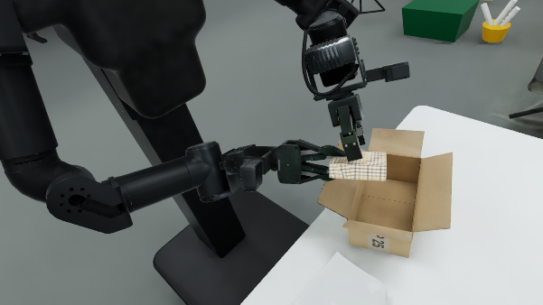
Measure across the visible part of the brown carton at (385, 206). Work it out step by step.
Real size ≈ 28.4 cm
Endpoints: (351, 245), (431, 156)
Apparent size = √((431 - 351)² + (245 - 156)²) = 120 px
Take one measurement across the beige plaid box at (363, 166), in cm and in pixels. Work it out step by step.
Real size ≈ 10.0 cm
Endpoints: (330, 166), (386, 166)
Apparent size = 386 - 330 = 56 px
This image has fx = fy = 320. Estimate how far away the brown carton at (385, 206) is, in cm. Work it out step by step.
Depth = focal length × real size / apparent size = 320 × 28.4 / 120 = 75.7 cm
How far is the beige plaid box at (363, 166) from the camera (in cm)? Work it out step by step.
Depth = focal length × real size / apparent size = 320 × 10.0 / 56 = 57.1 cm
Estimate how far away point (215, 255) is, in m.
1.416
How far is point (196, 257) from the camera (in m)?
1.423
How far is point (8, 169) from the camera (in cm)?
51.0
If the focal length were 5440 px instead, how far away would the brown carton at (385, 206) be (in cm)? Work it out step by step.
Depth = focal length × real size / apparent size = 5440 × 28.4 / 120 = 1287.5 cm
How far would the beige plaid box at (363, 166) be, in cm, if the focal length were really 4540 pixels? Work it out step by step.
Depth = focal length × real size / apparent size = 4540 × 10.0 / 56 = 810.7 cm
